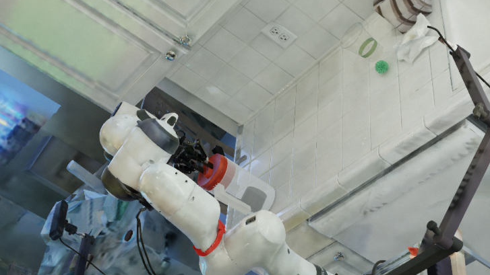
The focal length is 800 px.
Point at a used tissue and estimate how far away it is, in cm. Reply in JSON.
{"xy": [415, 31], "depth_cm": 229.4}
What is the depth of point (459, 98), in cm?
201.8
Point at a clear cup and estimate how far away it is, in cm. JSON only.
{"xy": [358, 35], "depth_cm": 246.2}
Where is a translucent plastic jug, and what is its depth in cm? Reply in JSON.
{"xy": [240, 191], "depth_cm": 248.7}
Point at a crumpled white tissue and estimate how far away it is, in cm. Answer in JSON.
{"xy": [412, 51], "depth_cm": 227.9}
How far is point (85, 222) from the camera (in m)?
4.135
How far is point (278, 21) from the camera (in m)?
2.658
